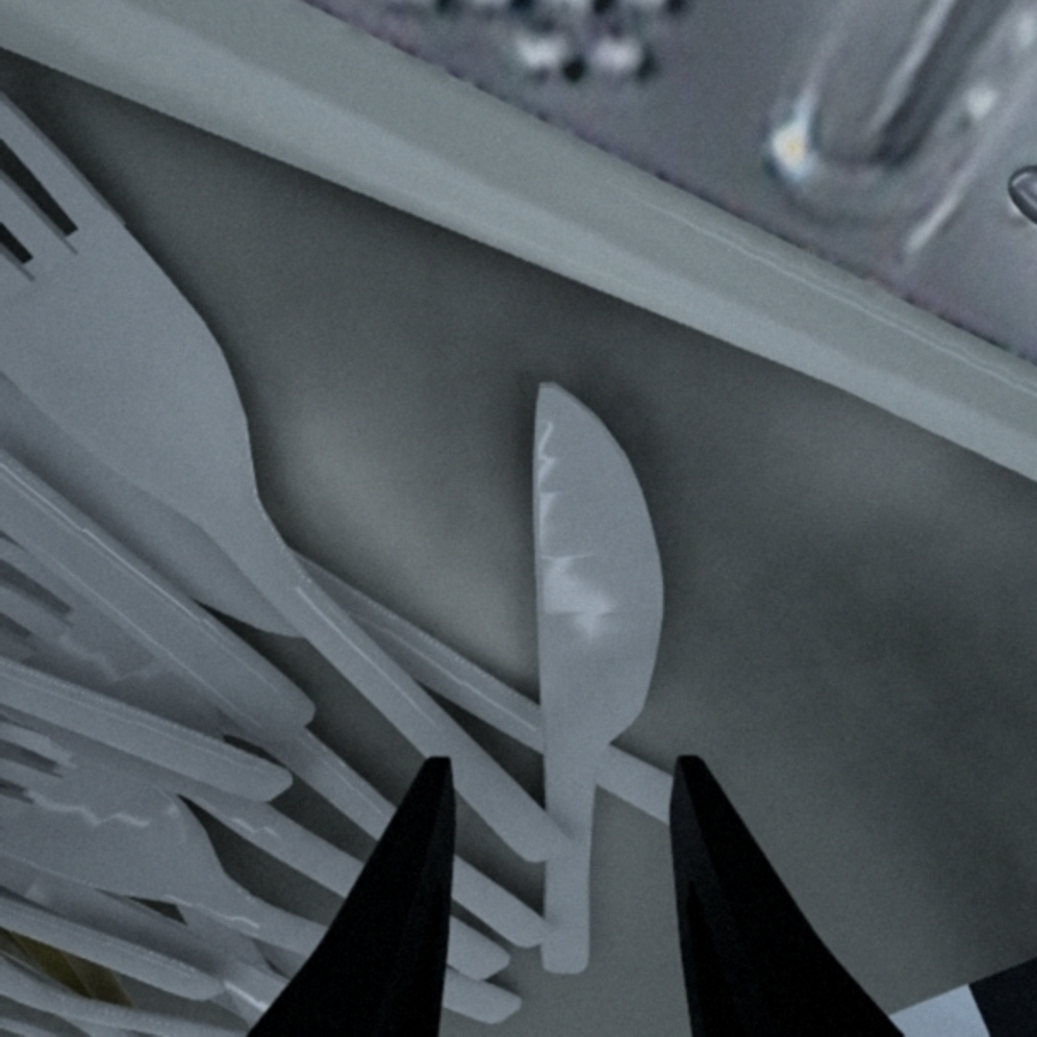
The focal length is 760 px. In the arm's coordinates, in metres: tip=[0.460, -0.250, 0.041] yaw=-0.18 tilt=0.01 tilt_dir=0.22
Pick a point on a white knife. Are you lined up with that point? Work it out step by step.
White knife: pixel (598, 638)
Spot straight below the gripper: (559, 672)
Offset right in the picture: about 0.006 m
Offset up in the picture: about 0.008 m
Picture right, in the arm's axes = (cos(yaw), sin(yaw)) = (cos(-0.18), sin(-0.18)) = (0.984, -0.179)
Picture up, in the arm's axes = (-sin(yaw), cos(yaw)) = (0.179, 0.984)
Move = offset right * picture right + offset up * picture up = 0.006 * (0.984, -0.179) + 0.008 * (0.179, 0.984) = (0.007, 0.007) m
Target = tip + move = (0.460, -0.250) + (0.007, 0.007) = (0.467, -0.243) m
Length of the move = sqrt(0.007^2 + 0.007^2) = 0.010 m
Lined up (within 0.02 m)? 0.010 < 0.02, so yes
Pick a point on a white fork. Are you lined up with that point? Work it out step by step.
White fork: pixel (262, 714)
Spot straight below the gripper: (559, 672)
Offset right in the picture: about -0.050 m
Offset up in the picture: about -0.009 m
Picture right, in the arm's axes = (cos(yaw), sin(yaw)) = (cos(-0.18), sin(-0.18)) = (0.984, -0.179)
Picture up, in the arm's axes = (-sin(yaw), cos(yaw)) = (0.179, 0.984)
Move = offset right * picture right + offset up * picture up = -0.050 * (0.984, -0.179) + (-0.009) * (0.179, 0.984) = (-0.051, 0.000) m
Target = tip + move = (0.460, -0.250) + (-0.051, 0.000) = (0.409, -0.250) m
Length of the move = sqrt((-0.051)^2 + 0.000^2) = 0.051 m
Lined up (within 0.02 m)? 0.051 >= 0.02, so no
